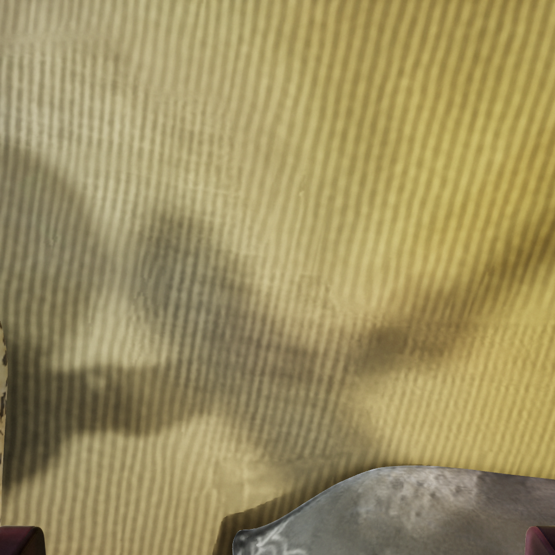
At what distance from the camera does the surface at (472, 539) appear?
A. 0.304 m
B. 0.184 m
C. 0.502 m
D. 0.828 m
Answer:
A. 0.304 m
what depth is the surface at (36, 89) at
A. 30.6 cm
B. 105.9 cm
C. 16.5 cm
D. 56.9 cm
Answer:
A. 30.6 cm
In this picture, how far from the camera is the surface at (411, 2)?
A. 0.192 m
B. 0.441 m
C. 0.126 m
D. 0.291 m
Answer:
D. 0.291 m
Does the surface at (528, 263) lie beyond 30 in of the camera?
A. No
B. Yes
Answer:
A. No
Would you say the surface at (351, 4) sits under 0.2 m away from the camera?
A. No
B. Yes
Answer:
A. No
